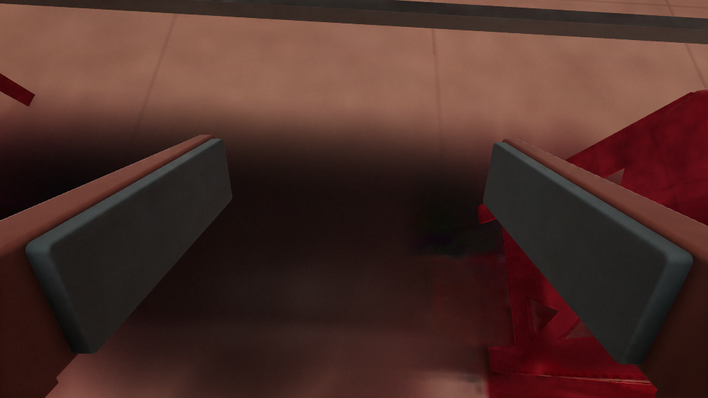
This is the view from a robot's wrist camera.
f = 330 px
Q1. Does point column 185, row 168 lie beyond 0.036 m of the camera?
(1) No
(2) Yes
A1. (2) Yes

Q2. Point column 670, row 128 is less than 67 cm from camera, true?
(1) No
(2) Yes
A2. (2) Yes

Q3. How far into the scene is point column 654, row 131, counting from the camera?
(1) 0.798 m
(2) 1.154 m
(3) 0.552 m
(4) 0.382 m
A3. (4) 0.382 m

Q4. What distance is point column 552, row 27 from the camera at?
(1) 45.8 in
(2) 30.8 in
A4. (2) 30.8 in

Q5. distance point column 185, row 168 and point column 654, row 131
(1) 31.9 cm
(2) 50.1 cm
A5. (2) 50.1 cm

